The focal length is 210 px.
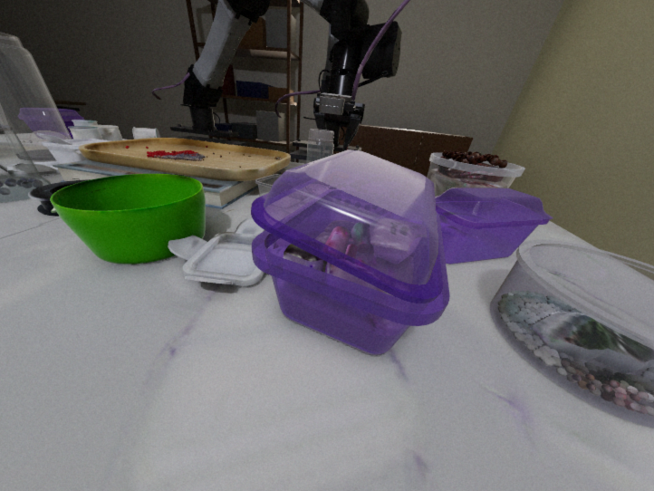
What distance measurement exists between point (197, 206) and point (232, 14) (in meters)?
0.552

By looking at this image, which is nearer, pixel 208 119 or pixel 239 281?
pixel 239 281

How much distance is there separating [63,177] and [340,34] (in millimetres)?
505

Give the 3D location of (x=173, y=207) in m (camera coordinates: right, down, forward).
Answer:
(-0.119, -0.029, 0.160)

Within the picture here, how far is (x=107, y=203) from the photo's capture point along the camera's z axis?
7.67 inches

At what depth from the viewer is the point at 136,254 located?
0.161 m

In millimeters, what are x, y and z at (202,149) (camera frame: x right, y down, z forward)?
(-266, -203, 443)

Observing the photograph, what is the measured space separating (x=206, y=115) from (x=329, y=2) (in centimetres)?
44.8

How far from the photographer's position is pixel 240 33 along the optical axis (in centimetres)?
50.1

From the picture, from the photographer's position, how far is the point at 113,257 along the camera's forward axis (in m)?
0.160

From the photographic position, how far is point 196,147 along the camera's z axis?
0.462 m

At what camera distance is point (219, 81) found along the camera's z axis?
585 mm

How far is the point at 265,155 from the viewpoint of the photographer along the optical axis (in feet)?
1.499

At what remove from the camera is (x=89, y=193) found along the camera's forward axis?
181mm

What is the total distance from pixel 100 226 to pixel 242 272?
0.098 metres

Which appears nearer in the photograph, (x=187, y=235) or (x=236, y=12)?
(x=187, y=235)

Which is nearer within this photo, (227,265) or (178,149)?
(227,265)
